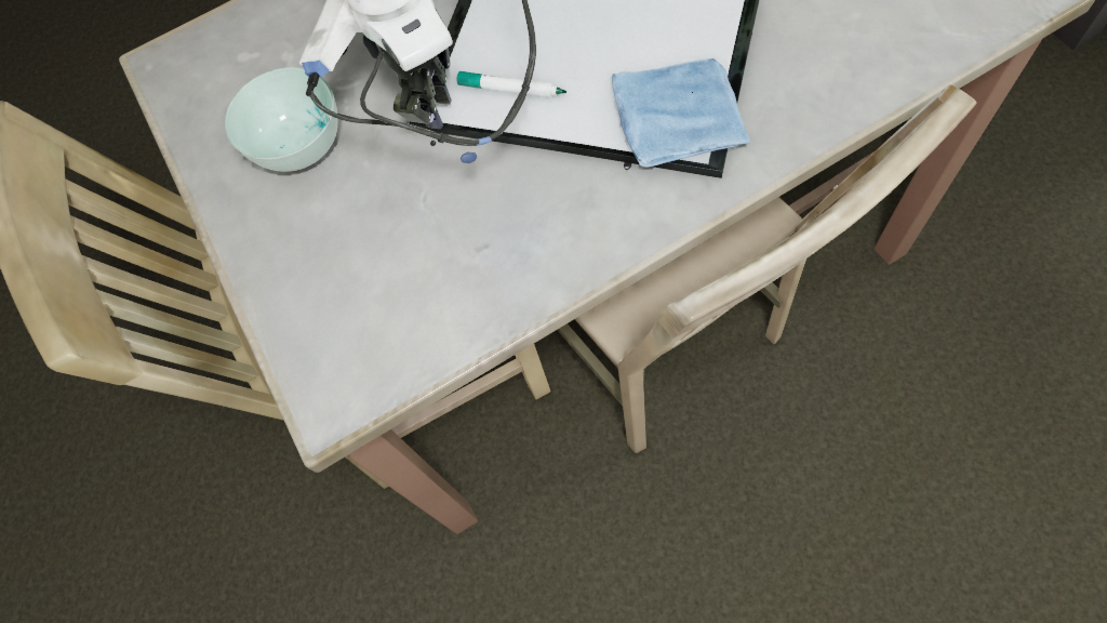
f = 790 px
Question: In this image, is the blue cloth narrower than 30 cm? True or false?
Answer: True

Question: what depth is the green bowl at
Answer: 111.4 cm

